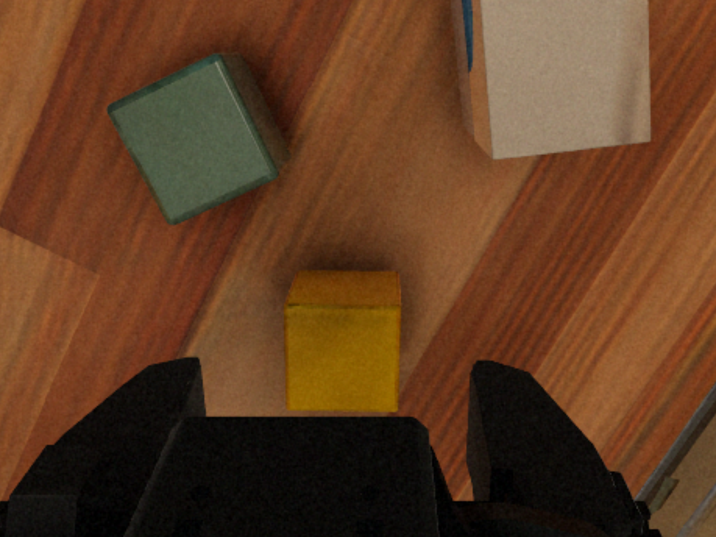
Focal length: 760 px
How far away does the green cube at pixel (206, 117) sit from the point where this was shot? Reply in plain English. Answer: Its depth is about 0.169 meters.
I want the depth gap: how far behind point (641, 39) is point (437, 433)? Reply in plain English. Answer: Approximately 0.089 meters.
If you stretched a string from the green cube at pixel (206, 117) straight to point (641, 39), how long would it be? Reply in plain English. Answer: That's roughly 0.091 meters.
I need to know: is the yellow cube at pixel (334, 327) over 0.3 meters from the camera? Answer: no
